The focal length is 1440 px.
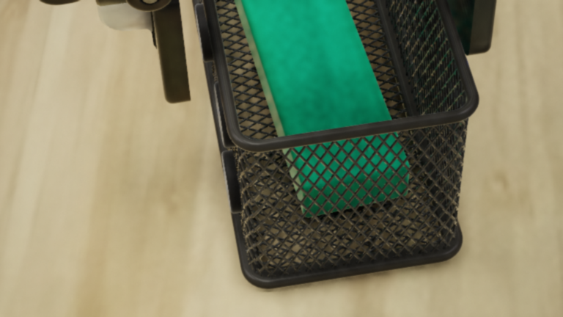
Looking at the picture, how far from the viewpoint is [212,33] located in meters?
0.354

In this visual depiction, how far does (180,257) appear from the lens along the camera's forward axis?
386 millimetres

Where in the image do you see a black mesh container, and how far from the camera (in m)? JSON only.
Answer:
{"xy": [413, 23], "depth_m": 0.397}

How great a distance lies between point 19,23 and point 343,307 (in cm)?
14.1

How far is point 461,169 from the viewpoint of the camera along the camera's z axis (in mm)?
360

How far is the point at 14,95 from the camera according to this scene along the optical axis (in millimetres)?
423

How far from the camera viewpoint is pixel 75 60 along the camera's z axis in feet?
1.414

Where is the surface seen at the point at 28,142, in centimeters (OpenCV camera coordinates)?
(-7.2, -0.5, 41.2)

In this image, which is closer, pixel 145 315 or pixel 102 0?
pixel 102 0

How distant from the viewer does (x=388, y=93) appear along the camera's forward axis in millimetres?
420

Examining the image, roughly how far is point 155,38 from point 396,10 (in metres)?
0.096

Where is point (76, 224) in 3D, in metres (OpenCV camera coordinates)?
(-0.056, 0.018, 0.394)

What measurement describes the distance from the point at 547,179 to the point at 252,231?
0.294ft

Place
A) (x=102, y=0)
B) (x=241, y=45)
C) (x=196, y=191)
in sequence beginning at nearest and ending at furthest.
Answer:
(x=102, y=0) < (x=196, y=191) < (x=241, y=45)

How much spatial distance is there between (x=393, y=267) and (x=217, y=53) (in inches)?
3.03

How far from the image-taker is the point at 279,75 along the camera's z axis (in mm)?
402

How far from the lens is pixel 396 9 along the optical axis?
1.379 feet

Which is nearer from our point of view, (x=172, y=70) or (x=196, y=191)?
(x=172, y=70)
